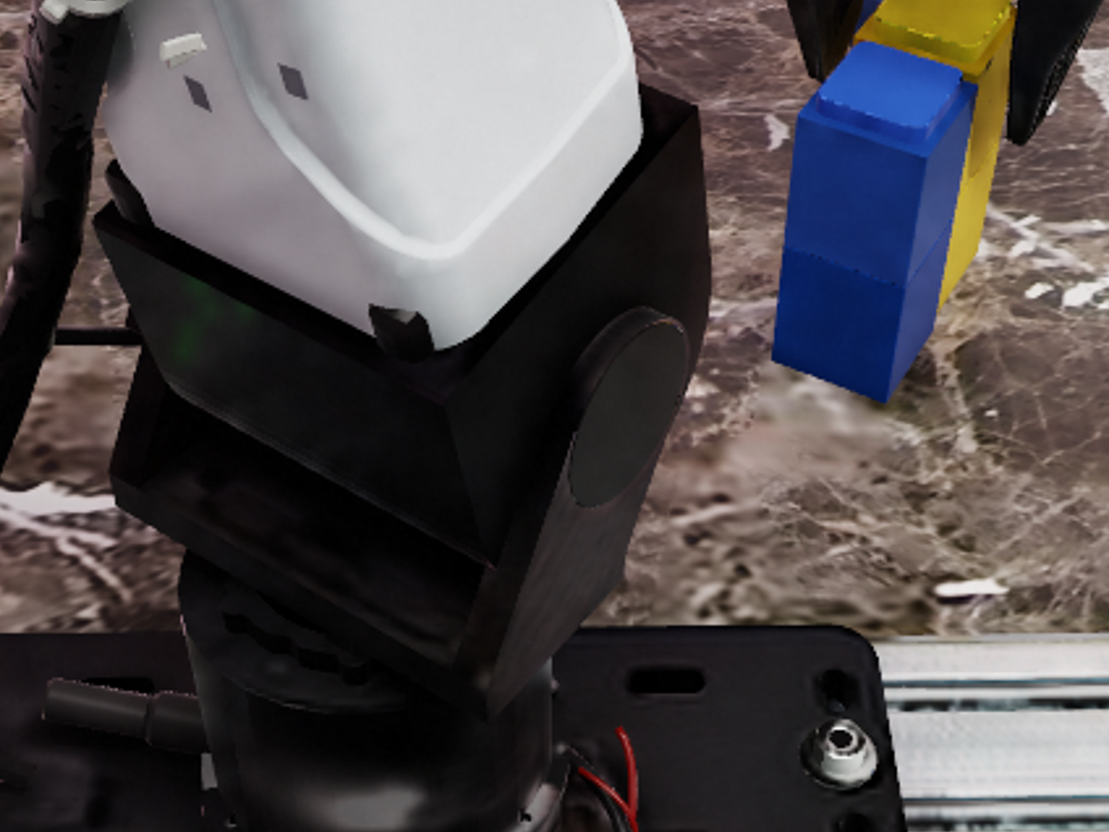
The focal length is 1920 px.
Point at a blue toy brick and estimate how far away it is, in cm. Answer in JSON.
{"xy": [872, 166], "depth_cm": 43.3}
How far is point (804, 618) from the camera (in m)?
0.430
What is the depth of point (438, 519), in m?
0.290
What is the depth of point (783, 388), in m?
0.483
